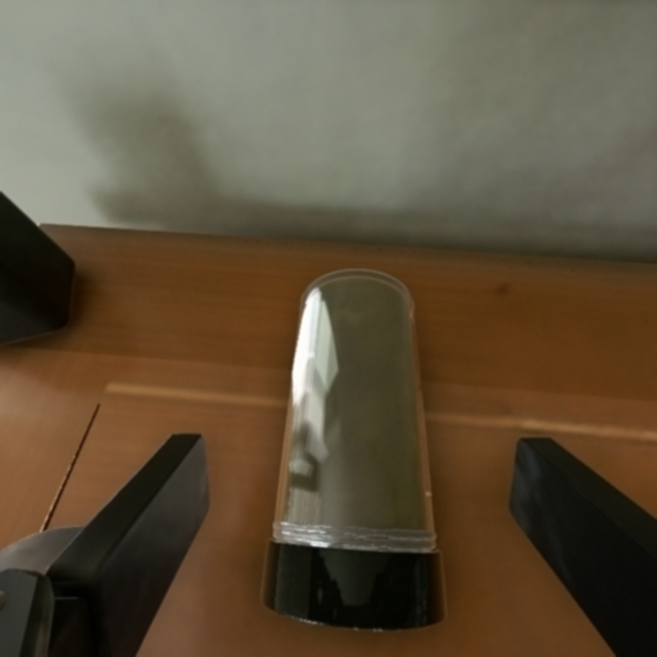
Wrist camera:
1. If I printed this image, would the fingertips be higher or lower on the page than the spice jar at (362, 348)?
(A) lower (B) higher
(A)
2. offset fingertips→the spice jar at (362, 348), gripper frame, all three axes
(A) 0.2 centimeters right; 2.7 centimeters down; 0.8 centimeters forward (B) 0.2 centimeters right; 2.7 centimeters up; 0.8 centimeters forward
(B)
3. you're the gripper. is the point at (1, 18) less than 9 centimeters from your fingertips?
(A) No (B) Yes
(A)
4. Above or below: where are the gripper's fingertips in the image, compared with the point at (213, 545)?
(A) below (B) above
(B)
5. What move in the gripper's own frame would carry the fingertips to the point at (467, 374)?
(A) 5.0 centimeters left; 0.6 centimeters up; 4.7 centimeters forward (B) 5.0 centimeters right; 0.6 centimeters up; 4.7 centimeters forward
(B)
